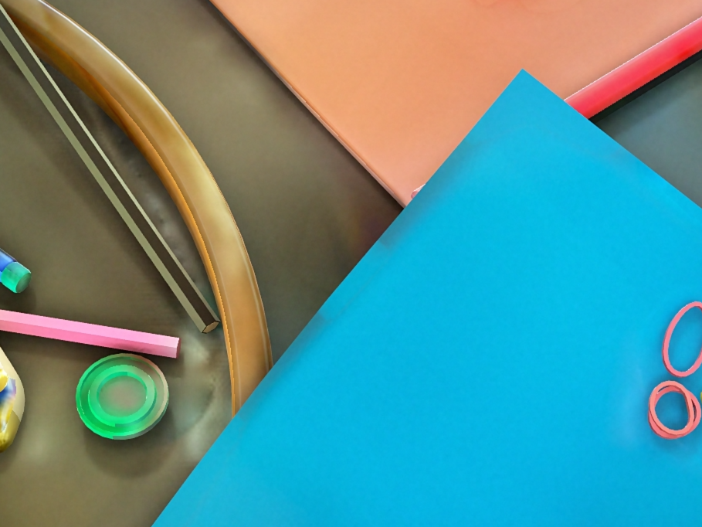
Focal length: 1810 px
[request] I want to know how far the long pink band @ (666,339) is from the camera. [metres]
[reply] 0.614 m
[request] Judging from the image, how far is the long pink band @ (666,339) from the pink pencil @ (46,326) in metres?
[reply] 0.210 m
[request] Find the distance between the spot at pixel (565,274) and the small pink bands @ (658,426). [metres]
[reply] 0.060 m
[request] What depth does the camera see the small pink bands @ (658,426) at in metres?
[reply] 0.603 m
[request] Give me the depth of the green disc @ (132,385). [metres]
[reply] 0.605 m
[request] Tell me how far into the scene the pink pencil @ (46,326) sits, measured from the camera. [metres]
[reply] 0.617 m
